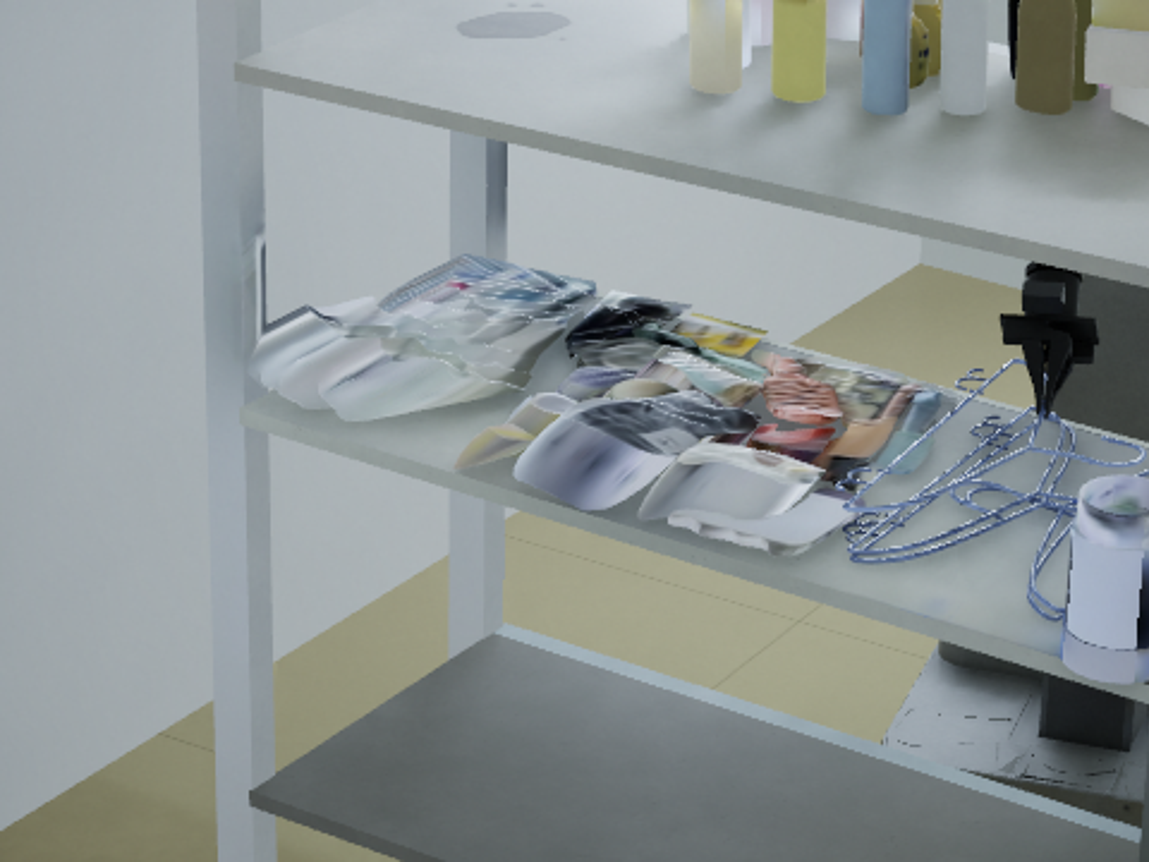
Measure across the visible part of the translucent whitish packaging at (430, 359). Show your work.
Real size ≈ 31.8 cm
Edges: (248, 359), (535, 359)
Size in pixels = 535 - 248 = 287 px
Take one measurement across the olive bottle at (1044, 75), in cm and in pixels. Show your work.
Real size ≈ 11.1 cm
Edges: (1043, 114), (1047, 7)
Size in pixels = √((1047 - 1043)² + (114 - 7)²) = 107 px
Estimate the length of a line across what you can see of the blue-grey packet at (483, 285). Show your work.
Real size ≈ 21.5 cm
Edges: (409, 281), (597, 293)
Size in pixels = √((597 - 409)² + (293 - 281)²) = 188 px
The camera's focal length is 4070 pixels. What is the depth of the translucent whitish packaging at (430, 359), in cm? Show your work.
Depth = focal length × real size / size in pixels = 4070 × 31.8 / 287 = 451.0 cm
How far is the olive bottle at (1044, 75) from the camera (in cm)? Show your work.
Depth = focal length × real size / size in pixels = 4070 × 11.1 / 107 = 422.2 cm
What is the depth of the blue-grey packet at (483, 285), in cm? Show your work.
Depth = focal length × real size / size in pixels = 4070 × 21.5 / 188 = 465.5 cm
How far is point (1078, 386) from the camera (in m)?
5.075
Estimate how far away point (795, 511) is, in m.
4.165
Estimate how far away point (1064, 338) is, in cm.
428.2
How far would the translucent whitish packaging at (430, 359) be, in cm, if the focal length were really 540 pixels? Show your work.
Depth = focal length × real size / size in pixels = 540 × 31.8 / 287 = 59.8 cm
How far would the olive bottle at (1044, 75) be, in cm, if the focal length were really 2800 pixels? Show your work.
Depth = focal length × real size / size in pixels = 2800 × 11.1 / 107 = 290.5 cm
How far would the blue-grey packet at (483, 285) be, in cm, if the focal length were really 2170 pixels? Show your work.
Depth = focal length × real size / size in pixels = 2170 × 21.5 / 188 = 248.2 cm
